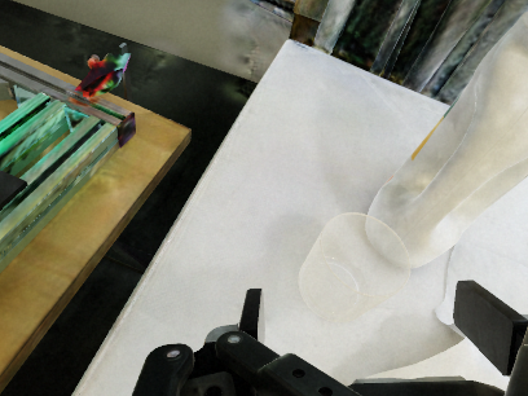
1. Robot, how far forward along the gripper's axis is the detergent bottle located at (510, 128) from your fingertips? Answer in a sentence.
The fingertips would draw even with the detergent bottle located at (510, 128) after a forward move of 5.9 cm.
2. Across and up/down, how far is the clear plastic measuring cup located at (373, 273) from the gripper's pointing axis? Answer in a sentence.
The in-plane displacement from the gripper axis to the clear plastic measuring cup located at (373, 273) amounts to 4.1 cm to the right and 3.3 cm down.
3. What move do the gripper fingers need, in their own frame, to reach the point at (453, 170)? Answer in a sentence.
In the end effector's own frame, reaching the point at (453, 170) takes a move of 7.9 cm to the right, 5.2 cm up and 7.4 cm forward.
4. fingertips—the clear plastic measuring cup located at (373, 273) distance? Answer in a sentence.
Measured from the fingertips, the clear plastic measuring cup located at (373, 273) is 11.4 cm away.
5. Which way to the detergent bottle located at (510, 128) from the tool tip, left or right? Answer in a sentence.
The lateral correction needed for the detergent bottle located at (510, 128) is to the right.
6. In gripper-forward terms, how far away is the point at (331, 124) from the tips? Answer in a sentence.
The forward offset of the point at (331, 124) from the gripper's fingertips along the gripper's axis is 25.7 cm.
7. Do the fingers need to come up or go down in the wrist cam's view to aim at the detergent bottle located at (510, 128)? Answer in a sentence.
To point straight at the detergent bottle located at (510, 128), the robot's hand shifts in its camera picture up.
